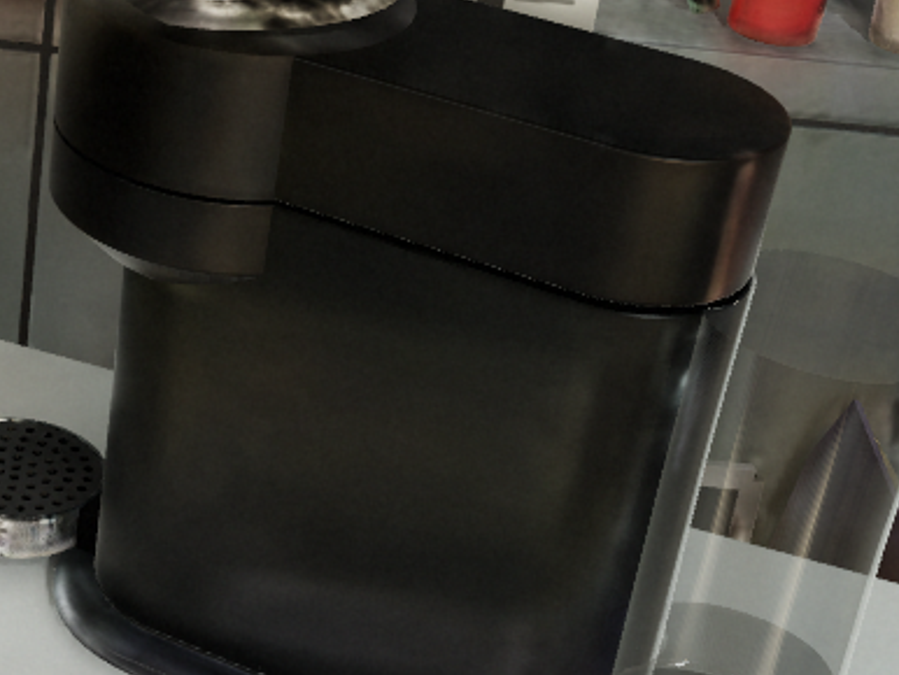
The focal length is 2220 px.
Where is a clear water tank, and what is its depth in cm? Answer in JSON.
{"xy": [741, 569], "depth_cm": 84.1}
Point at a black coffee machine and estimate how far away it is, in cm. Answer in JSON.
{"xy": [378, 413], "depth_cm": 87.8}
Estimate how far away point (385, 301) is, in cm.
85.4
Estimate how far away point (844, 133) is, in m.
1.597
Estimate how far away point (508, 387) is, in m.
0.846
